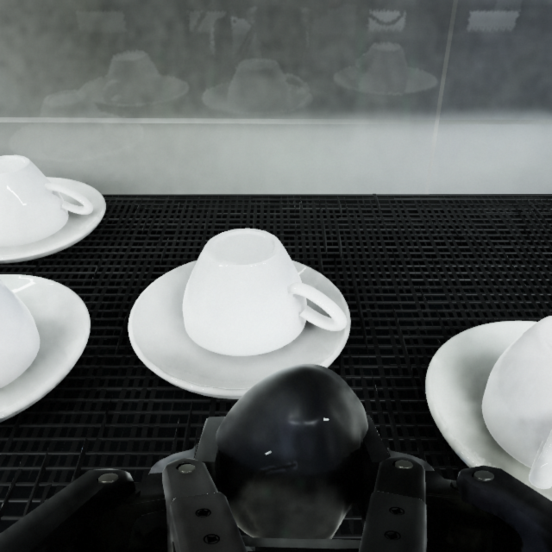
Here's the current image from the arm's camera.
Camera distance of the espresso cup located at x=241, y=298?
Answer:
28.6 cm.
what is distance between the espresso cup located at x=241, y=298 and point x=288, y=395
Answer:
14.1 cm.
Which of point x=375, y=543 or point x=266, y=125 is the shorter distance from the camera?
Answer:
Point x=375, y=543.
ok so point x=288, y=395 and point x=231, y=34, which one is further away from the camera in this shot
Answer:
Point x=231, y=34.
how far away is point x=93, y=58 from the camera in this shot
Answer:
41.7 cm.
